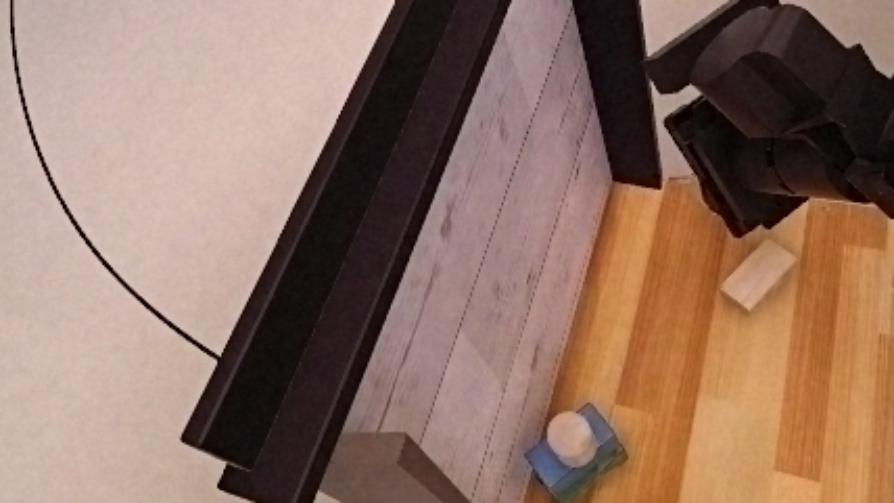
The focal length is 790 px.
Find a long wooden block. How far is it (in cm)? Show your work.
Pixel: (761, 278)
Endpoints: (732, 304), (785, 248)
Span in pixels = √((785 − 732)² + (304 − 248)²) = 77 px
Actual span ≈ 6.2 cm
Distance from the camera = focal length × actual span ÷ span in pixels = 790 × 6.2 ÷ 77 = 63.6 cm
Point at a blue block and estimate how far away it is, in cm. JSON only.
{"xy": [548, 468], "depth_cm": 53.2}
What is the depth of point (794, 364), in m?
0.589
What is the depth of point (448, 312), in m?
0.403
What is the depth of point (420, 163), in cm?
31.4
